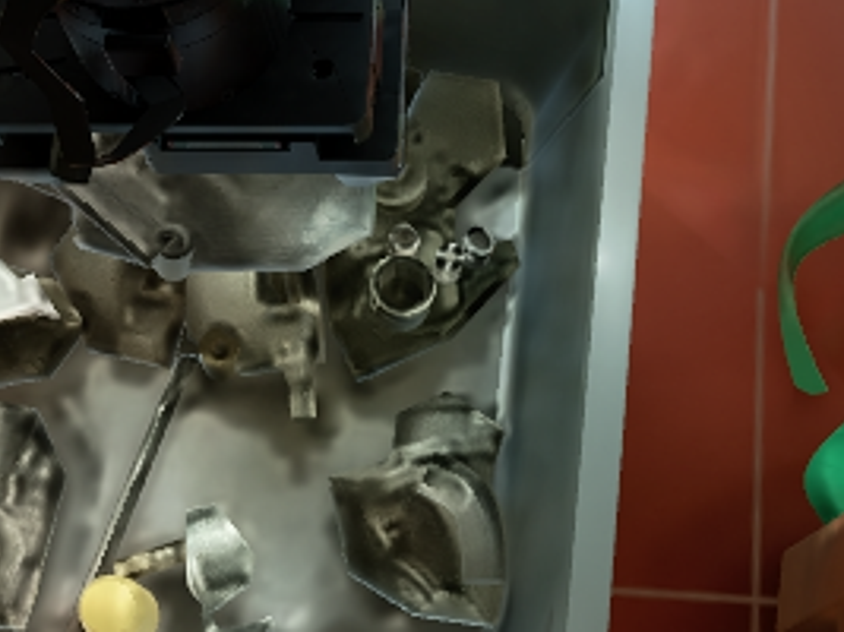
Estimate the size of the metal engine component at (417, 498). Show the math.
Actual size ~ 8.4 cm
Edges: (417, 405), (417, 616)
Size in the image = 616 - 405 = 211 px
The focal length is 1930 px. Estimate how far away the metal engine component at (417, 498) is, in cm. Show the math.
Distance = focal length * actual size / size in the image = 1930 * 8.4 / 211 = 76.8 cm
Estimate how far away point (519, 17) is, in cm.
83.6
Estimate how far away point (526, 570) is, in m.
0.749
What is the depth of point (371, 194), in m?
0.592
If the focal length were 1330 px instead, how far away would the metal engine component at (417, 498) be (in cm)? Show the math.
Distance = focal length * actual size / size in the image = 1330 * 8.4 / 211 = 52.9 cm
